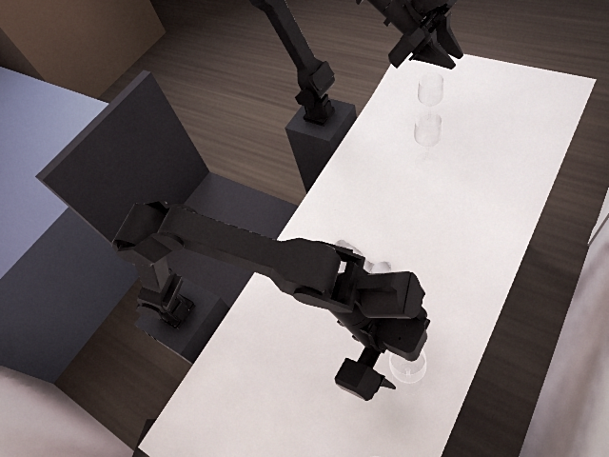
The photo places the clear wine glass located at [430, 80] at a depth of 102 cm.
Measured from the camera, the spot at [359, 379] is 60 cm away.
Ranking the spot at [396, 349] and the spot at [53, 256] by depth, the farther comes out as the spot at [53, 256].
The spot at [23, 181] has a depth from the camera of 164 cm.
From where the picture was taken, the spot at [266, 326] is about 89 cm away.
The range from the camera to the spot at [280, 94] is 238 cm.
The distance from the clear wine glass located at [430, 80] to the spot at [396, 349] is 68 cm.
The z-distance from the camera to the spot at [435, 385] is 76 cm.
